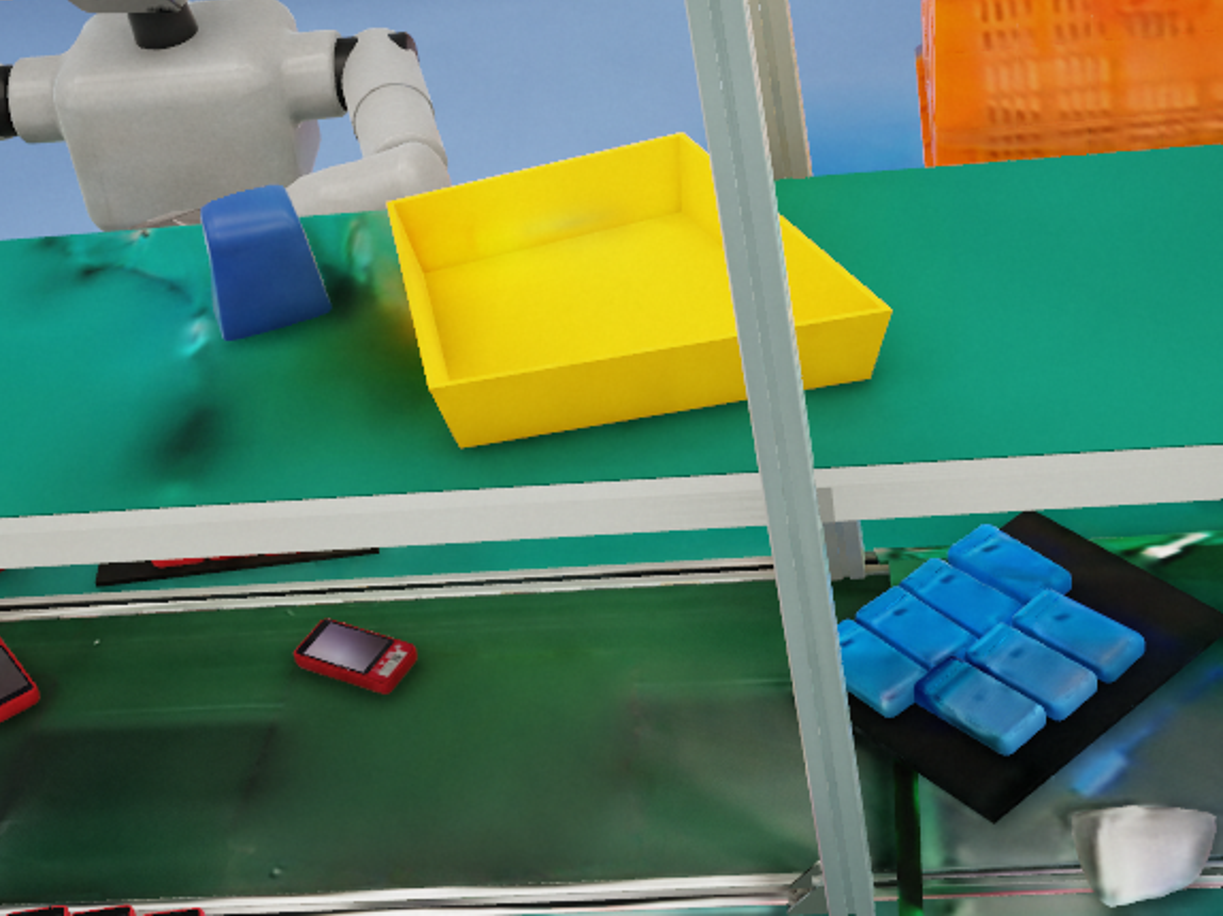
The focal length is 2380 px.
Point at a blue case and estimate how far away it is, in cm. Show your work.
Pixel: (1019, 661)
Edge pixels: (983, 637), (1083, 702)
Size in the image = √((1083 - 983)² + (702 - 637)²) = 119 px
Physical size ≈ 11.7 cm
Distance = focal length × physical size / size in the image = 2380 × 11.7 / 119 = 234.0 cm
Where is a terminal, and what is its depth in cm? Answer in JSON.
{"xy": [388, 667], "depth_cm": 243.8}
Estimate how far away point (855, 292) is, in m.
1.935
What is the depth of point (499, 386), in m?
1.908
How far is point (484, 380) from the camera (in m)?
1.901
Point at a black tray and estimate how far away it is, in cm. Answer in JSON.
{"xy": [964, 767], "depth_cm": 221.7}
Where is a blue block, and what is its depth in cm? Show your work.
Pixel: (254, 282)
Edge pixels: (234, 194), (279, 327)
Size in the image = √((279 - 234)² + (327 - 194)²) = 140 px
Physical size ≈ 12.6 cm
Distance = focal length × physical size / size in the image = 2380 × 12.6 / 140 = 214.2 cm
